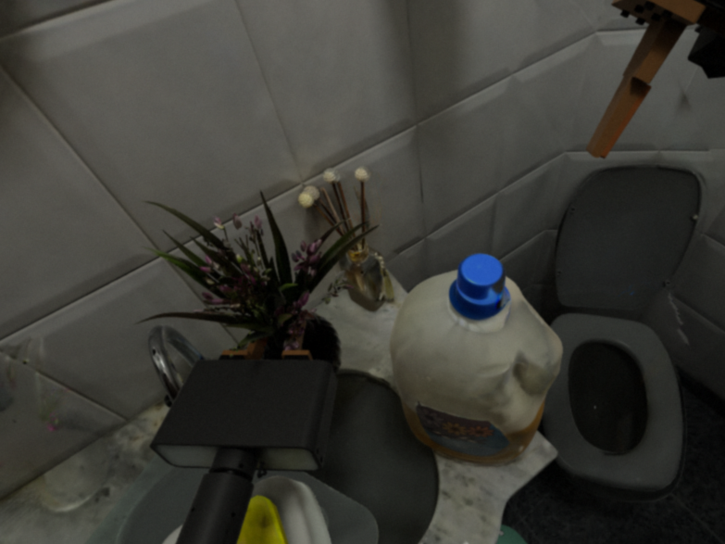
**Question:** What depth would a depth sensor at the camera report for the large detergent jug at (x=460, y=385)? Report lengths in millimetres. Reply in plain English.
**Answer:** 392 millimeters, roughly.

**Question:** Depth reading at the grey toilet seat at (x=647, y=474)? Report lengths in millimetres. Reply in plain English.
**Answer:** The grey toilet seat at (x=647, y=474) sits about 865 millimeters away.

**Question:** is point (x=450, y=276) closer than 220 millimeters to the camera
(yes/no)
**Answer:** No.

**Question:** Estimate the depth separation of the raised grey toilet lid at (x=630, y=233) relative to point (x=246, y=266). Report lengths in millimetres. Reply in plain English.
**Answer:** by 611 millimeters

**Question:** what is the distance from camera to point (x=567, y=523) minus the distance to point (x=402, y=339)
Report lengths in millimetres. Reply in plain English.
**Answer:** Roughly 737 millimeters.

**Question:** From where this photo was taken, how far away is the pink flower plant at (x=278, y=302)? Report lengths in millimetres. Reply in plain English.
**Answer:** Its depth is about 411 millimeters.

